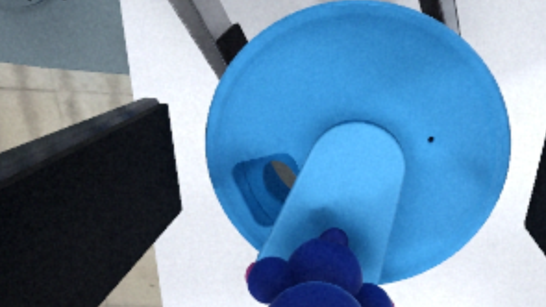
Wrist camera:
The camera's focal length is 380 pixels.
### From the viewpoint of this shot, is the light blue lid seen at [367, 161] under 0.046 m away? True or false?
false

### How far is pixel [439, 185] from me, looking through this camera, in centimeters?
9.4 cm, roughly.

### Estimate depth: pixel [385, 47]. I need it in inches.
It's roughly 3.3 in from the lens.

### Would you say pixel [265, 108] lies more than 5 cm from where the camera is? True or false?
true

